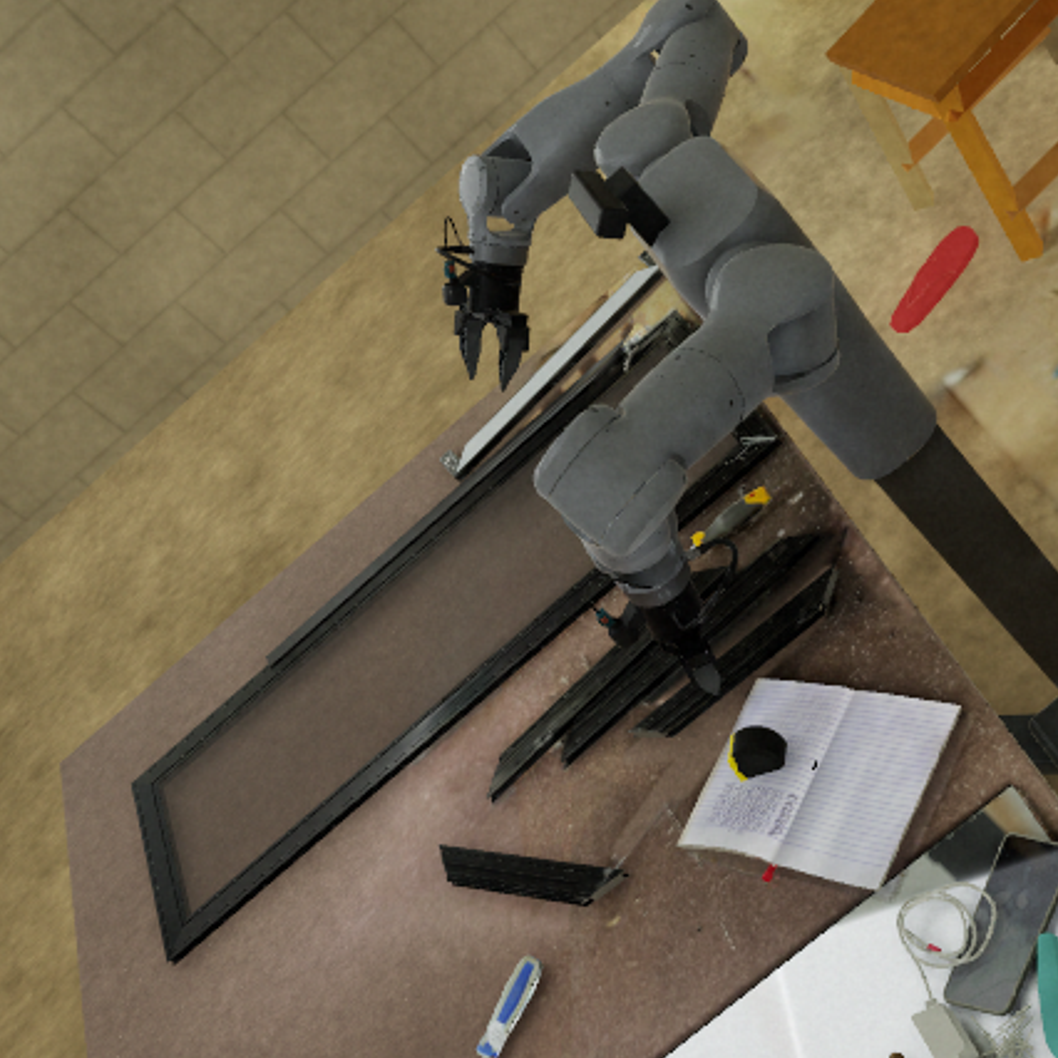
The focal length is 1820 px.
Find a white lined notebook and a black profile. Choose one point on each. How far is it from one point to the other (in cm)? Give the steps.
White lined notebook: at (858, 751), depth ≈ 191.0 cm
Black profile: at (778, 627), depth ≈ 209.2 cm
Gap across the image ≈ 14.6 cm
Depth gap = 209.2 - 191.0 = 18.2 cm
Total distance = √(gap across the image² + depth gap²) = √(14.6² + 18.2²) = 23.3 cm
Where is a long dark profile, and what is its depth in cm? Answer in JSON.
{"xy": [614, 661], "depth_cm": 221.8}
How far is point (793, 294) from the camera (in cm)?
172.6
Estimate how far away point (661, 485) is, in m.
1.578
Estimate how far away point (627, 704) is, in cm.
216.1
